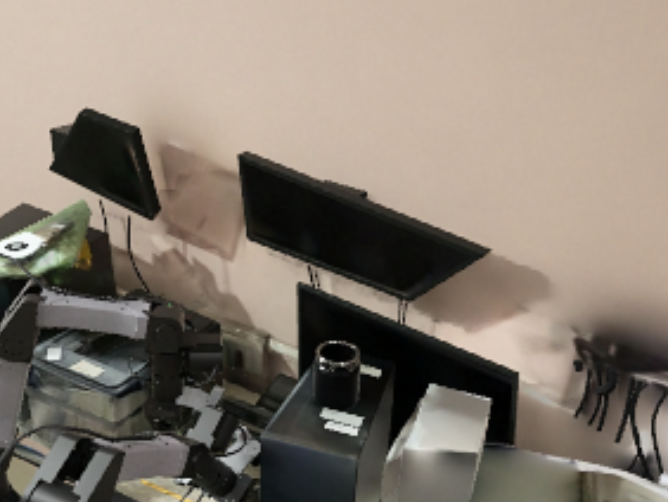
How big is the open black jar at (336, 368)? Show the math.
Physical size: about 11.3 cm
Edges: (336, 341), (336, 409)
Size in the image = 409 - 341 = 68 px
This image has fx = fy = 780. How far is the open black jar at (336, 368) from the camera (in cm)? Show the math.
Depth = focal length * physical size / size in the image = 780 * 11.3 / 68 = 129.6 cm
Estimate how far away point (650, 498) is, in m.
1.328
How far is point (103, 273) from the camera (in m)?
1.809
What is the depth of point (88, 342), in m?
1.672
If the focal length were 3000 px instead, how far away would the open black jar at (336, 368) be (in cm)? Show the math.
Depth = focal length * physical size / size in the image = 3000 * 11.3 / 68 = 498.5 cm
